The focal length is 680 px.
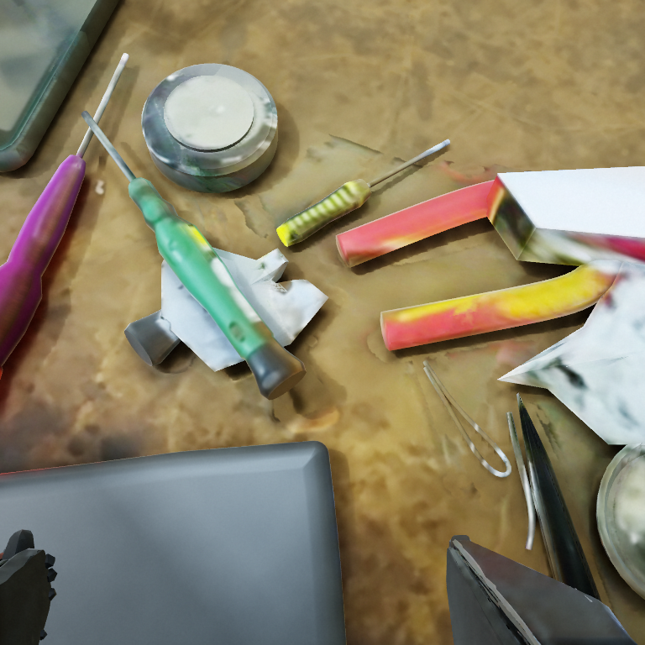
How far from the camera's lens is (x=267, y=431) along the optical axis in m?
0.245

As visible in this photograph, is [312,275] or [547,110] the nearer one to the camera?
[312,275]

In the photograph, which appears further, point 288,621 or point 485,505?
point 485,505

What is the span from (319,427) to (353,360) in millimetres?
29

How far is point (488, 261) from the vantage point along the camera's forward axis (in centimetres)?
27.3

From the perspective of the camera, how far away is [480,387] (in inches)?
10.01

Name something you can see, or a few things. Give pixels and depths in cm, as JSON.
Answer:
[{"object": "purple screwdriver", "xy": [36, 243], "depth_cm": 24.8}, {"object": "black tapered strip", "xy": [554, 531], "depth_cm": 23.5}, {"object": "white block", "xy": [584, 231], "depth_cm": 24.1}, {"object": "pliers", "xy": [480, 311], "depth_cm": 24.8}, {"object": "small screwdriver", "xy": [314, 221], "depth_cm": 26.4}, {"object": "green handled screwdriver", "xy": [276, 361], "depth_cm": 22.4}]

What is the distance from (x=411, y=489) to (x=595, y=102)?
19.1 cm

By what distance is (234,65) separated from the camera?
0.300 meters

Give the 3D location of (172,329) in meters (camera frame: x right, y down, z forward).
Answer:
(-0.053, 0.003, 0.242)

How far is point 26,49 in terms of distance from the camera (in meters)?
0.280

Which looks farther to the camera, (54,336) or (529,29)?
(529,29)

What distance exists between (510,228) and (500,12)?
0.127 meters

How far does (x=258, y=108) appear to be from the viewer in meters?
0.273

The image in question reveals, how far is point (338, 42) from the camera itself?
30.7 centimetres

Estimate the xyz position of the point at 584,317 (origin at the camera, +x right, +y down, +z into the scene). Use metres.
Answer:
(0.103, -0.002, 0.266)

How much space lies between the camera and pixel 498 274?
10.67 inches
